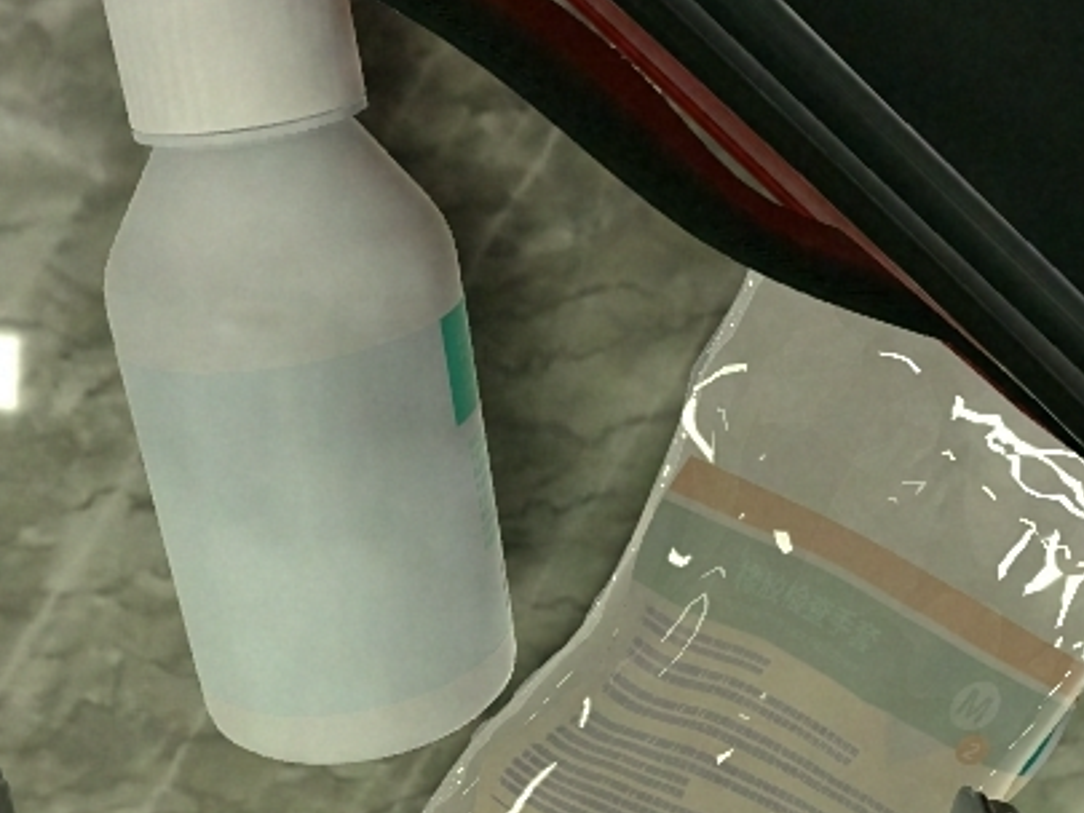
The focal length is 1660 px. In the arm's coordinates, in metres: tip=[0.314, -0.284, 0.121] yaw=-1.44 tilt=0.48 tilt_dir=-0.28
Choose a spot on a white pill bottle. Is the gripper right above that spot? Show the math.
White pill bottle: pixel (373, 538)
Where the gripper would land: (404, 422)
Gap right in the picture: about -0.004 m
Gap up in the picture: about -0.015 m
Picture right, in the arm's axes = (cos(yaw), sin(yaw)) = (cos(-1.44), sin(-1.44)) = (0.130, -0.991)
Picture up, in the arm's axes = (-sin(yaw), cos(yaw)) = (0.991, 0.130)
Move = gap right * picture right + gap up * picture up = -0.004 * (0.130, -0.991) + (-0.015) * (0.991, 0.130) = (-0.015, 0.002) m
Target = tip + move = (0.314, -0.284) + (-0.015, 0.002) = (0.299, -0.282) m
Length of the move = sqrt((-0.015)^2 + 0.002^2) = 0.015 m
Lined up (within 0.02 m)? 0.015 < 0.02, so yes
